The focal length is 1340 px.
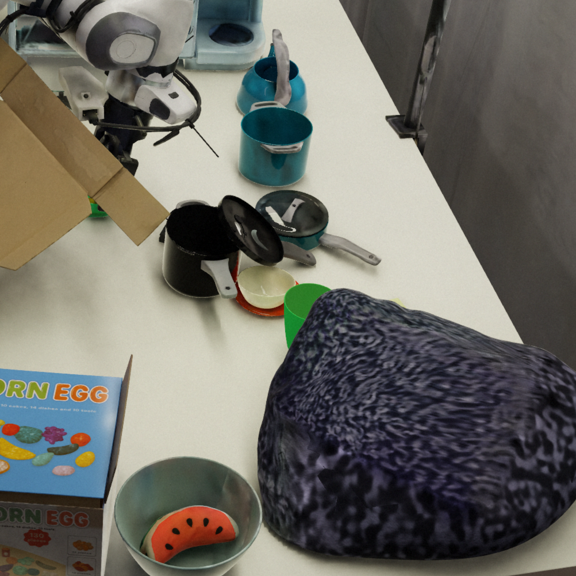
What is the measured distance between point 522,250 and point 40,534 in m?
1.31

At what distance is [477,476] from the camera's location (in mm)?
1516

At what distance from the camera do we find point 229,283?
5.957 ft

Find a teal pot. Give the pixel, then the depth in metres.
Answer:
(268, 158), 2.080 metres

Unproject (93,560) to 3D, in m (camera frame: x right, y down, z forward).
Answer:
(-0.209, 0.292, 1.434)

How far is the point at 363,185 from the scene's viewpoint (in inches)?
84.64

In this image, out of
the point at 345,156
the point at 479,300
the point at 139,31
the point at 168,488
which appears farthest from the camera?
the point at 345,156

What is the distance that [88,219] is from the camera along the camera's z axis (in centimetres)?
200.9

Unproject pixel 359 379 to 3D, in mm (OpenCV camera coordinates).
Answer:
(84, 108, 1571)

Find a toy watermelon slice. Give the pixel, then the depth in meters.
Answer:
[205,522], 1.516 meters

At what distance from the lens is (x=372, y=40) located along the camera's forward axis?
3162mm

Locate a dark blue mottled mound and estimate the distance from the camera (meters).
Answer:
(367,377), 1.575 meters

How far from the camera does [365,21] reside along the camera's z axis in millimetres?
3337

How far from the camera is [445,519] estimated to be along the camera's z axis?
4.925ft

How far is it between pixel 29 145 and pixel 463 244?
0.68 metres

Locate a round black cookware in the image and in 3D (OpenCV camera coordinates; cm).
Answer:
(286, 218), at (-0.2, -10.4, 199.3)

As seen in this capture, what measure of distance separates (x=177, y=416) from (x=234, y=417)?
7.3 cm

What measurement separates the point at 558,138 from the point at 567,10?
21.6 cm

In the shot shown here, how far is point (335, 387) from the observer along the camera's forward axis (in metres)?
1.57

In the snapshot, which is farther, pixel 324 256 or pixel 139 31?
pixel 324 256

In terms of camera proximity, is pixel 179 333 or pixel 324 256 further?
pixel 324 256
